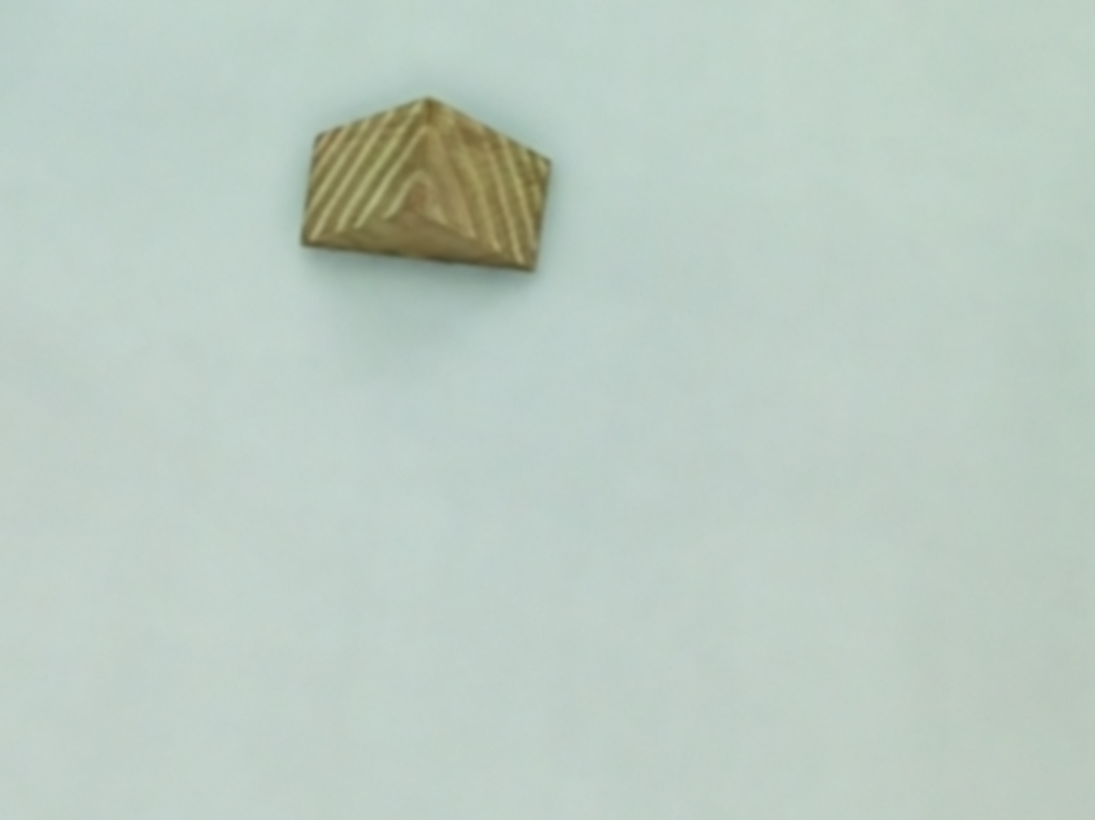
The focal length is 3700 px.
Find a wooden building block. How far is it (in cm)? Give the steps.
Position in the image: (434, 210)
Edges: (311, 165), (547, 192)
Size in the image = √((547 - 311)² + (192 - 165)²) = 238 px
True size ≈ 4.7 cm
Distance from the camera = focal length · true size / size in the image = 3700 · 4.7 / 238 = 73.1 cm
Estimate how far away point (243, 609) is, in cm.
70.8
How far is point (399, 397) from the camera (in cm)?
72.1
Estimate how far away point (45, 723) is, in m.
0.70
